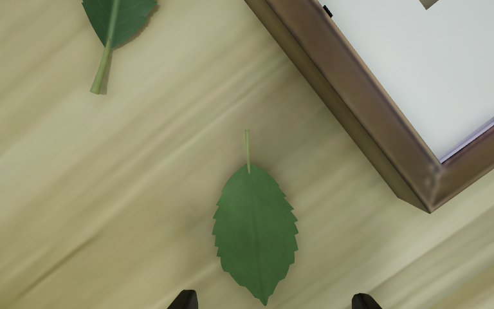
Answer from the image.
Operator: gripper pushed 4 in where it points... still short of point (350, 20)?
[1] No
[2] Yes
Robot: 1
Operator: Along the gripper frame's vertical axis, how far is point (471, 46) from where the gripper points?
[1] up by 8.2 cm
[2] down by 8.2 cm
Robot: 1
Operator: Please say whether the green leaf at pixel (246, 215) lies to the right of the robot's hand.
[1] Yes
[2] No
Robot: 2
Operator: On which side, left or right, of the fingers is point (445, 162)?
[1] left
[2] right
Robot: 2
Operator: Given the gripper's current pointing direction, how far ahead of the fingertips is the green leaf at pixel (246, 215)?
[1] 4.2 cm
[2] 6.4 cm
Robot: 1
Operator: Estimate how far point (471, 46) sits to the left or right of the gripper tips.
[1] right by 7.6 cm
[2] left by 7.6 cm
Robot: 1
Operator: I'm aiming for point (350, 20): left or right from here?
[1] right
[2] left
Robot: 1
